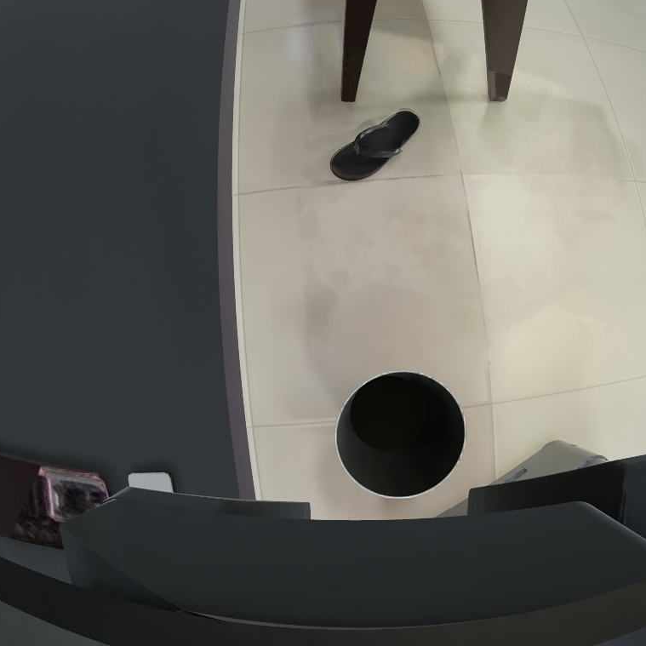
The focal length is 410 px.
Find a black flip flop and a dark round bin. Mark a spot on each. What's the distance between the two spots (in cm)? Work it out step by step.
Black flip flop: at (382, 136), depth ≈ 102.9 cm
Dark round bin: at (396, 415), depth ≈ 98.1 cm
Offset across the image ≈ 73.3 cm
Depth offset = 102.9 - 98.1 = 4.8 cm
Straight-line distance = sqrt(offset across the image^2 + depth offset^2) = sqrt(73.3^2 + 4.8^2) = 73.5 cm
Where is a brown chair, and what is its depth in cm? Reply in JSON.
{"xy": [498, 20], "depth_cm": 73.4}
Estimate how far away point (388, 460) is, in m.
0.904
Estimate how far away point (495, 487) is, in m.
0.095
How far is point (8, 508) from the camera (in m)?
0.163
